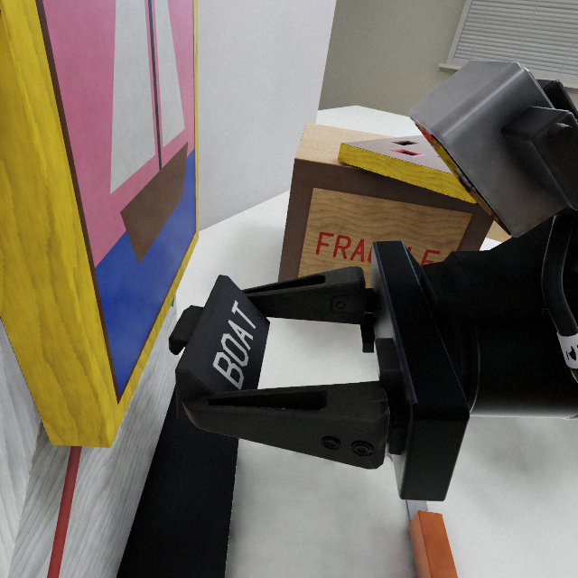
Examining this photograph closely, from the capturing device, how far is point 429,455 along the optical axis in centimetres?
11.0

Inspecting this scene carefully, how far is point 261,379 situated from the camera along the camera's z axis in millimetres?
325

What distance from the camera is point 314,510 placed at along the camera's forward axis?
0.24 metres

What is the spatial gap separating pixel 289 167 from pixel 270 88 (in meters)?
0.17

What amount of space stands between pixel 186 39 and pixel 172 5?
21mm

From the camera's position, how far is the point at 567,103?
0.296 ft

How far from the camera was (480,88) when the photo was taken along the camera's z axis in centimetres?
8.9

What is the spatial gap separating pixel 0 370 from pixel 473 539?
28.2cm

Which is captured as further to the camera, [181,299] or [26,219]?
[181,299]

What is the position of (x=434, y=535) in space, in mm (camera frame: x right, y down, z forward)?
(88, 148, 217)

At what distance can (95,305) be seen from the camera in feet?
0.26

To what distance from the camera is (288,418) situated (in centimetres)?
12.0

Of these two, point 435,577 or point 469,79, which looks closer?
point 469,79

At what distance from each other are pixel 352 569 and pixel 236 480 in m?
0.09

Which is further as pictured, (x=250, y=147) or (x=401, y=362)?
(x=250, y=147)

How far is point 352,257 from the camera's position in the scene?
387 millimetres

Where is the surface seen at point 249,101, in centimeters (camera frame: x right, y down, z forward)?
(-5.9, -28.3, 54.3)
